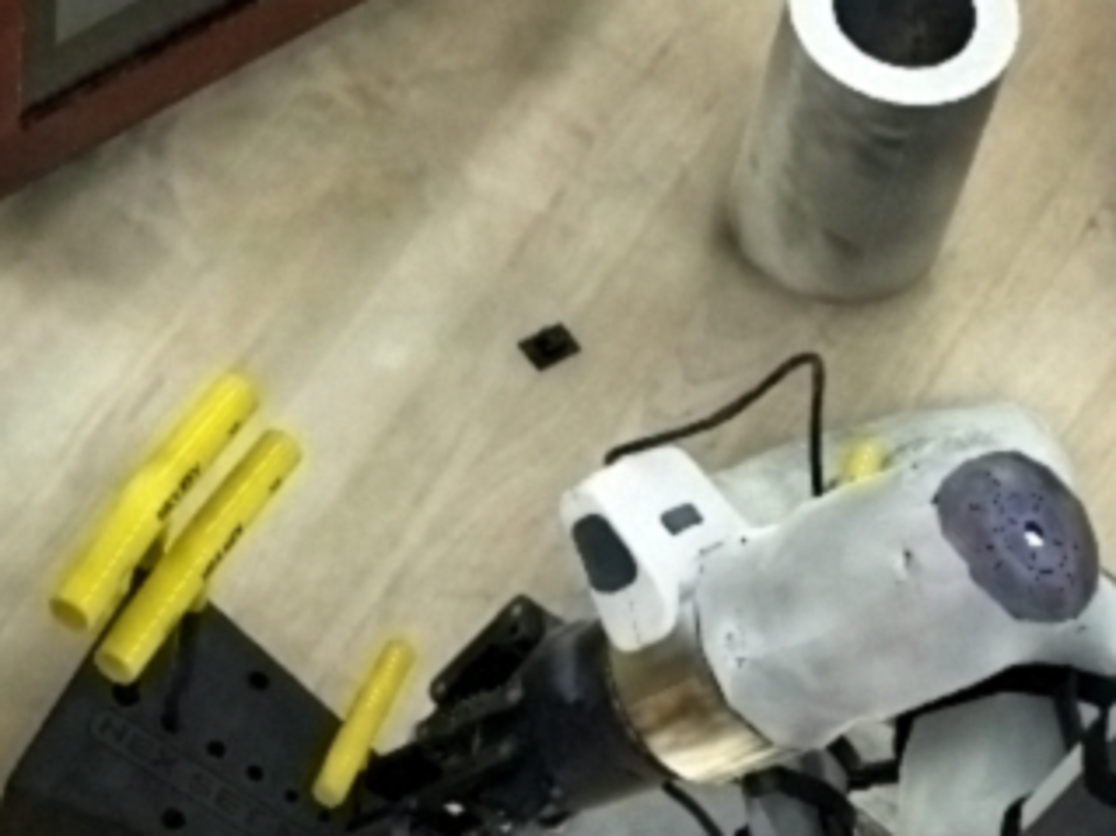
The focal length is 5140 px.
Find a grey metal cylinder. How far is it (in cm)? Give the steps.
Position in the image: (876, 180)
Edge pixels: (763, 75), (978, 147)
Size in pixels = √((978 − 763)² + (147 − 75)²) = 227 px
Actual size ≈ 9.9 cm
Distance = focal length × actual size ÷ size in pixels = 5140 × 9.9 ÷ 227 = 224.2 cm
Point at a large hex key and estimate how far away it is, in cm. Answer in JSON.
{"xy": [183, 571], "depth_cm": 199.7}
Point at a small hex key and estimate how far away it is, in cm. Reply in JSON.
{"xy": [341, 771], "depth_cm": 203.8}
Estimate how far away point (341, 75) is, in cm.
235.7
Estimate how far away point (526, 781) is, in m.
2.027
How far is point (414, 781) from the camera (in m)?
2.112
